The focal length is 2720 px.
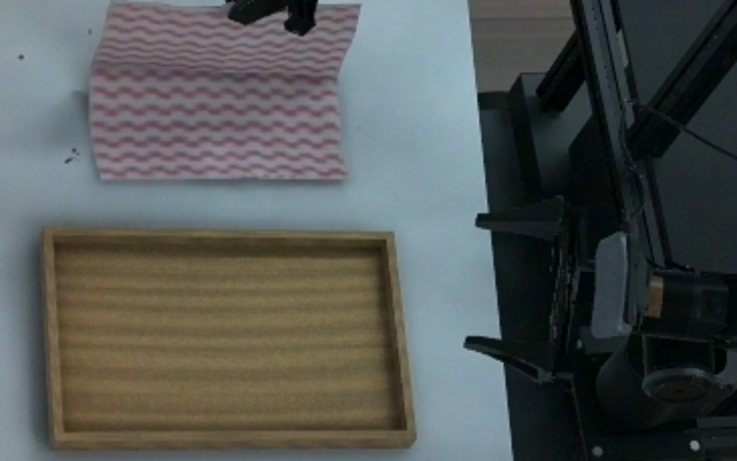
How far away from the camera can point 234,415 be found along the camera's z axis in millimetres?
2377

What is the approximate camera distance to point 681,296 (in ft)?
7.456

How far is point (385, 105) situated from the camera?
255.5 centimetres

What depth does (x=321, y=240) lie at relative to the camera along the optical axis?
2456mm

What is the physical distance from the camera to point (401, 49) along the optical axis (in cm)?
258.5

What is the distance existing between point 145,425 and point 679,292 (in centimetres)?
47.3

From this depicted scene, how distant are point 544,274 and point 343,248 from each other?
2.340 feet

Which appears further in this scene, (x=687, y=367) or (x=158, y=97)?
(x=158, y=97)

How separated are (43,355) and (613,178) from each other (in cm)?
60.8

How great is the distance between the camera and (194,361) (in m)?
2.389

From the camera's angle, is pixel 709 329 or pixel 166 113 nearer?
pixel 709 329

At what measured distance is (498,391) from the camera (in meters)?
2.460

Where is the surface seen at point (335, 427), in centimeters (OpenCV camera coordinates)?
(-2.9, 17.3, 239.6)

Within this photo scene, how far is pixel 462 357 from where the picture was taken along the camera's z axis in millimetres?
2465

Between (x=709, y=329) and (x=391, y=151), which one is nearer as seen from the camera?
(x=709, y=329)

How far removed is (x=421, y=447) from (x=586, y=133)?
0.786 m

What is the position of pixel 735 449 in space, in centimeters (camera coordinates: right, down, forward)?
(33.7, 20.1, 250.1)

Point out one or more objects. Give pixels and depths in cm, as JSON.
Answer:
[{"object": "pink striped towel", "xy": [250, 85], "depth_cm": 250.7}, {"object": "wooden tray", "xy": [81, 439], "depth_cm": 231.4}]
